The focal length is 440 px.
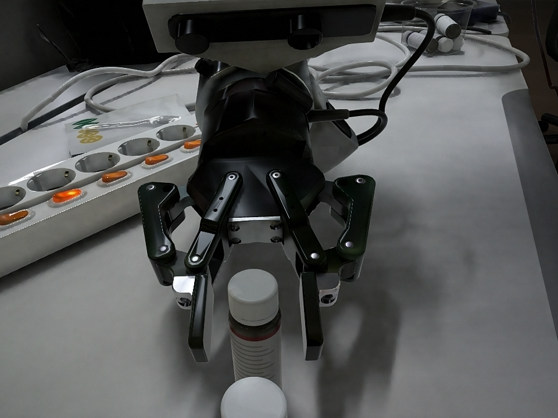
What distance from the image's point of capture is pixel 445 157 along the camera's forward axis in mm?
456

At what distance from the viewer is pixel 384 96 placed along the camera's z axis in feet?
1.042

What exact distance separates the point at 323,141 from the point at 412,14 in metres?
0.111

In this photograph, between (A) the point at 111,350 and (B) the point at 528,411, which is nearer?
(B) the point at 528,411

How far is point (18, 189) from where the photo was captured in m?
0.342

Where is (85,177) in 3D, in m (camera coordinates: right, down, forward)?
(-0.160, -0.026, 0.351)

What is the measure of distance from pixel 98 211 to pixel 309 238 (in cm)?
19.6

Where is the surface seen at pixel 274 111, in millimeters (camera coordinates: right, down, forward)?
(-3, -60, 269)

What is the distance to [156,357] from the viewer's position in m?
0.252

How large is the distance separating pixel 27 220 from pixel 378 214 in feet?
0.899

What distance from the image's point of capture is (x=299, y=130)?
0.890 ft

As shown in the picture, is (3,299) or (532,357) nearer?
(532,357)

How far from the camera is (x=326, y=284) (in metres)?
0.216

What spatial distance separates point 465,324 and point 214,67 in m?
0.230

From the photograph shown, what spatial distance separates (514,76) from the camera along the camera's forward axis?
26.02 inches

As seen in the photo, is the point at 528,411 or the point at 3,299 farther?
the point at 3,299

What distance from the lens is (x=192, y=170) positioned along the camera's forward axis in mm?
397
